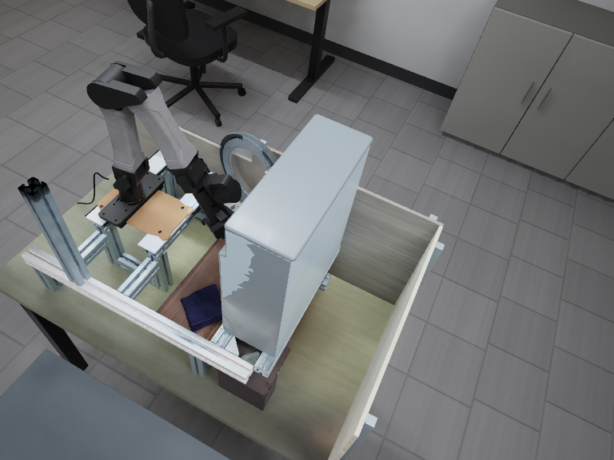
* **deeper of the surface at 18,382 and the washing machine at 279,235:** surface at 18,382
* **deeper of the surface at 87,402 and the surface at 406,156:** surface at 406,156
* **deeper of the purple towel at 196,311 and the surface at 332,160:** purple towel at 196,311
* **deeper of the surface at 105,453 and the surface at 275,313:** surface at 105,453
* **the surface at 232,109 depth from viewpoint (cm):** 308.0
